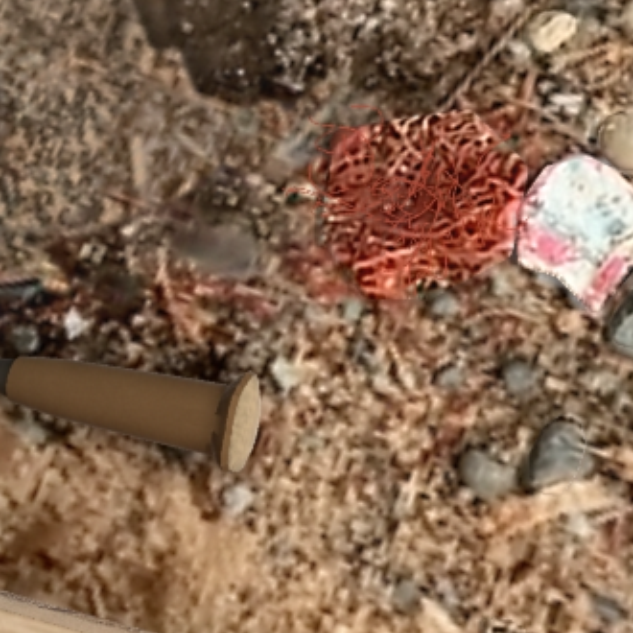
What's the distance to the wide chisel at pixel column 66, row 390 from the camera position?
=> 71.3 cm.
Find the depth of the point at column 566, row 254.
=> 73.1 cm.
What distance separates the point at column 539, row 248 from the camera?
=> 73.3 cm.
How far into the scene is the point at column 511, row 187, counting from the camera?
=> 74.4 cm.
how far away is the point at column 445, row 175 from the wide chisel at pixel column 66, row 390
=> 22.3 cm.
